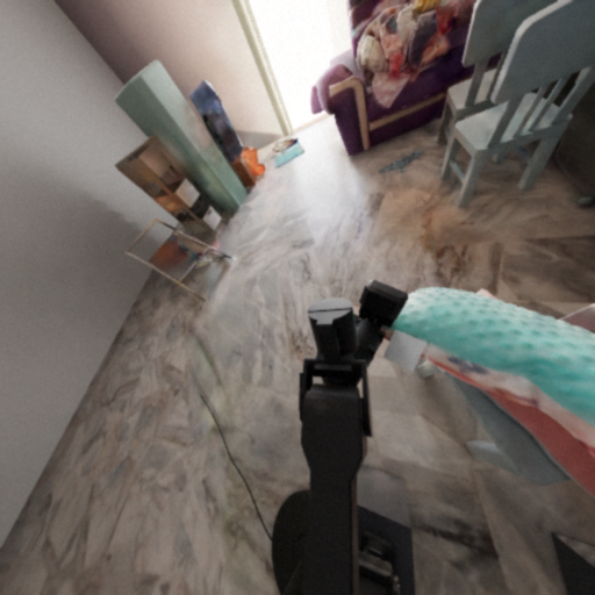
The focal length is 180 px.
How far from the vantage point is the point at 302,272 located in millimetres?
1294

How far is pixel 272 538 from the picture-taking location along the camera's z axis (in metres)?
0.718

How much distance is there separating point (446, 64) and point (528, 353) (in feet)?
6.641

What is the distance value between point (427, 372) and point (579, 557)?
457 millimetres

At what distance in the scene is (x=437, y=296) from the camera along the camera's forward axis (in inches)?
13.24

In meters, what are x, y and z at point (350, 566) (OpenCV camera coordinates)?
(0.040, 0.204, 0.139)

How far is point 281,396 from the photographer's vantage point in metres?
0.964

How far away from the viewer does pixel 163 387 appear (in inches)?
52.13

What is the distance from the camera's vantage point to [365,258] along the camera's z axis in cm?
114.3

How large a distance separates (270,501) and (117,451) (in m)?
1.180

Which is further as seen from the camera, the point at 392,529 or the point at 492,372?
the point at 392,529

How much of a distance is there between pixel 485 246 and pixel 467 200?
30.1 centimetres

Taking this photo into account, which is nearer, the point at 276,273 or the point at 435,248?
the point at 435,248

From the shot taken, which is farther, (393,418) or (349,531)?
(393,418)

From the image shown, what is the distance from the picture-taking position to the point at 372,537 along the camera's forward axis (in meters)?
0.410

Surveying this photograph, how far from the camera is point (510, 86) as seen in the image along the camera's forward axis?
622mm

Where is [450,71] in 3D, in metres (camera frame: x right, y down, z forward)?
(1.040, -1.538, 1.247)
